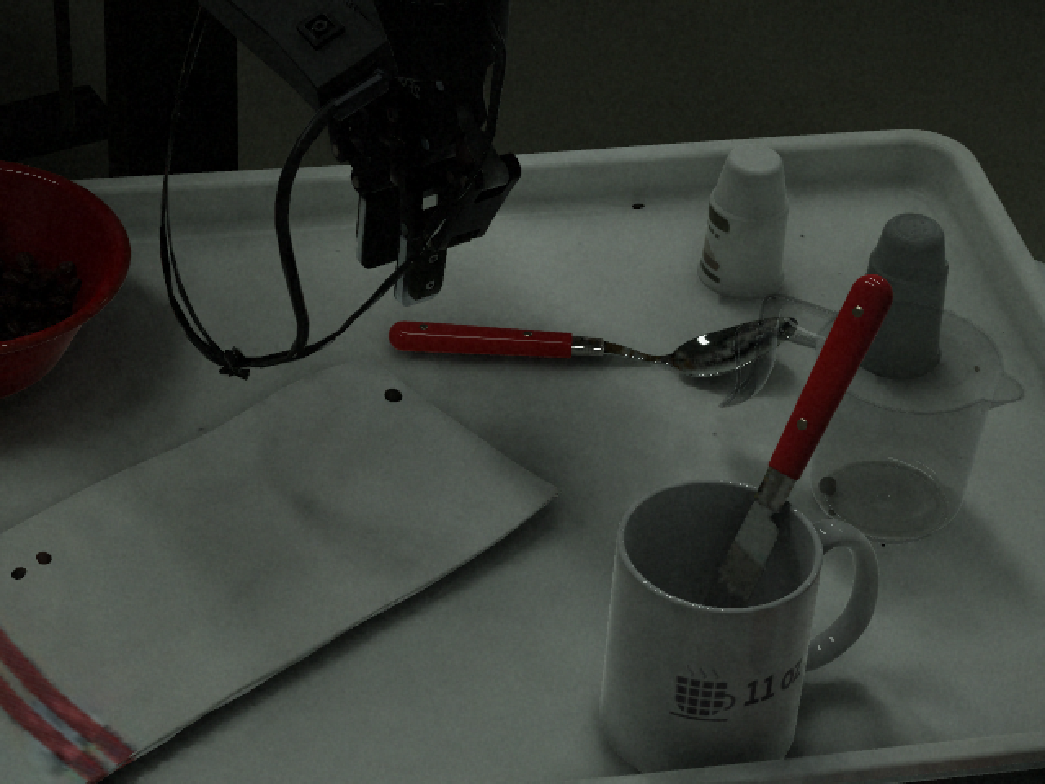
Any idea how wide the white salt shaker at (745,263) is?
[1] 0.04m
[2] 0.06m
[1] 0.04m
Which of these two is further from the camera: the red handled utensil at (784,469), the white salt shaker at (745,263)?
[1] the white salt shaker
[2] the red handled utensil
[1] the white salt shaker
How long is the white salt shaker at (745,263), as best you can tell?
[1] 0.08m
[2] 0.15m
[1] 0.08m
Compute the depth of the white towel in camera coordinates.
[1] 0.75m
[2] 1.25m
[3] 0.45m
[4] 2.08m
[2] 1.25m
